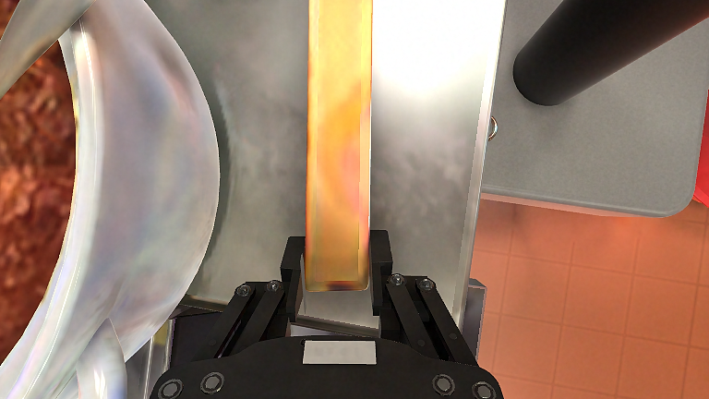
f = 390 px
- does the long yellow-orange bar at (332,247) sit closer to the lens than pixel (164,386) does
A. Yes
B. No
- B
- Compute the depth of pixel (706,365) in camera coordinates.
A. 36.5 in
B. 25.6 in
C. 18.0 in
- A
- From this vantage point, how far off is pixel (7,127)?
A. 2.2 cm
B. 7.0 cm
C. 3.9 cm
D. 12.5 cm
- D
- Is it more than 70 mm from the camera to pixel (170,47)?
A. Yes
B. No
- A
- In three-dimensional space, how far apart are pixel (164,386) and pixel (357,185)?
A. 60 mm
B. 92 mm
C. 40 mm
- B
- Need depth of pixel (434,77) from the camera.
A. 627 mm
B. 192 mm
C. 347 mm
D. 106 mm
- B
